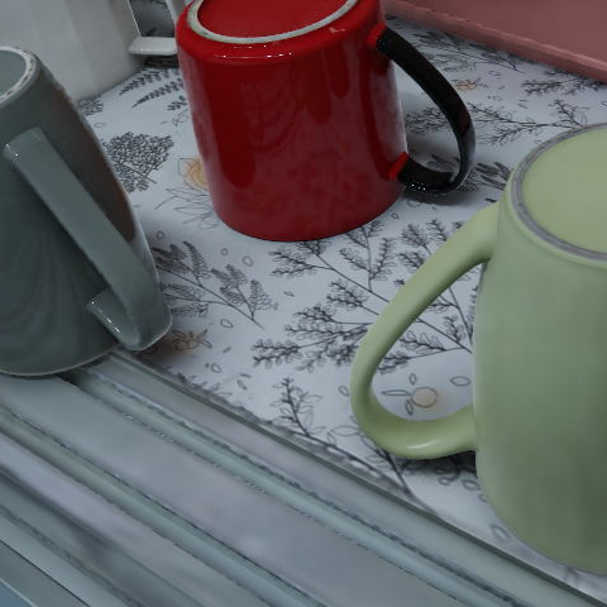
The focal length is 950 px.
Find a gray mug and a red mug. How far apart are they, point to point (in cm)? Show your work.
Gray mug: pixel (5, 176), depth: about 31.1 cm
Red mug: pixel (271, 147), depth: about 36.5 cm
Gap in the image plane: about 8.6 cm
Depth gap = 36.5 - 31.1 = 5.4 cm
Total distance = sqrt(gap in the image plane^2 + depth gap^2) = sqrt(8.6^2 + 5.4^2) = 10.2 cm
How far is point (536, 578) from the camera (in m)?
0.268
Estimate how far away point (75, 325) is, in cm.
34.8
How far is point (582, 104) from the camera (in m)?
0.437
